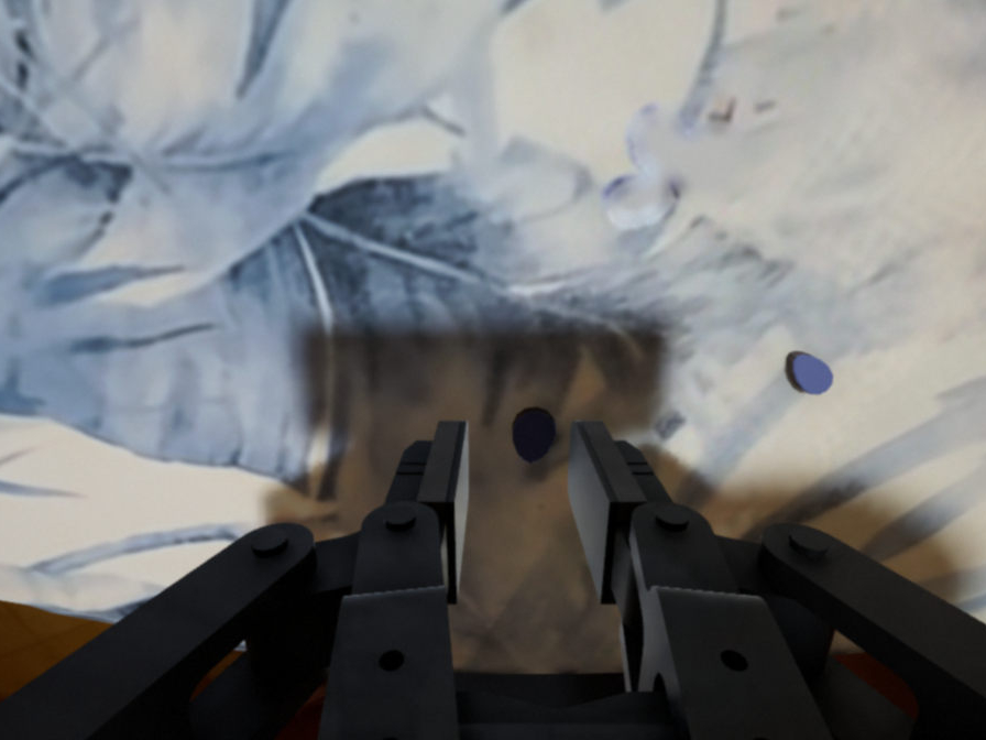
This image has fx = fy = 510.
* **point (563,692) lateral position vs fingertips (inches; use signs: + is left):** -1.6
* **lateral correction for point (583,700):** right
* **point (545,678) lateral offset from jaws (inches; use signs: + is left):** -1.2
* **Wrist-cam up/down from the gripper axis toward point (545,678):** down
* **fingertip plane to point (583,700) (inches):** 5.0
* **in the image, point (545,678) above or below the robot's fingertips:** below
